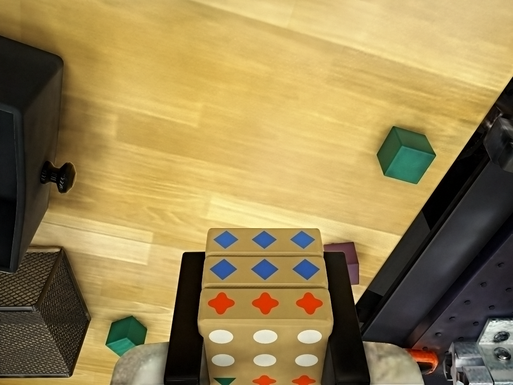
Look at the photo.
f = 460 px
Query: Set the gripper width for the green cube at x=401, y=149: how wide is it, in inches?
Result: 1.4 in
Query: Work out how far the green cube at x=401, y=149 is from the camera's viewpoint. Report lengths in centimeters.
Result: 29.5 cm
